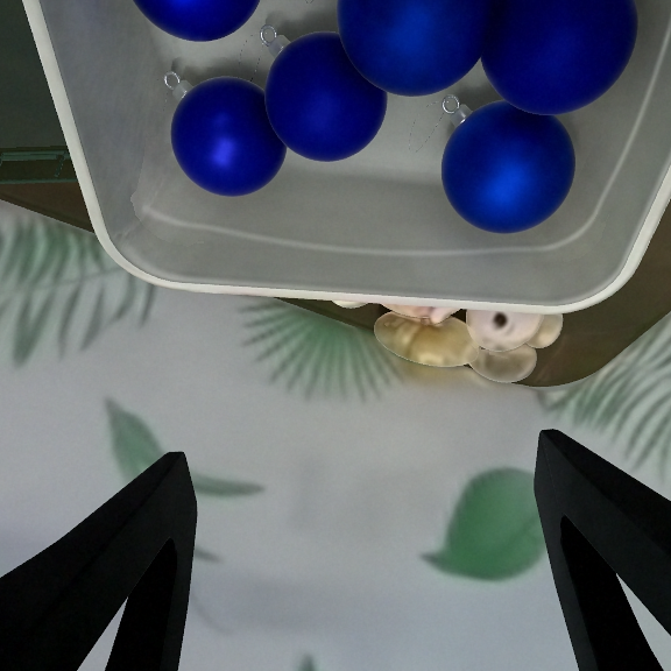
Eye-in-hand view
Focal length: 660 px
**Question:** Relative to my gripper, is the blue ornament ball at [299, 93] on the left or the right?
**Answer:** left

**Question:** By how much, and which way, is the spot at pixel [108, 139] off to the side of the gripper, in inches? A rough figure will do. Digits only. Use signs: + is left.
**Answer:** +4

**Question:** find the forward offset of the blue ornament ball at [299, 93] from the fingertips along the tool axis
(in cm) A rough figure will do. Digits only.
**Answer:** 17

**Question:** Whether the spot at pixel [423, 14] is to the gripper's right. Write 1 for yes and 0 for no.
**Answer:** 1

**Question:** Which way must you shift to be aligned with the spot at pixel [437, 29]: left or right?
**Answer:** right

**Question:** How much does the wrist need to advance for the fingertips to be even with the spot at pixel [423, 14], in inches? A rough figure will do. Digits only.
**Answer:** 6

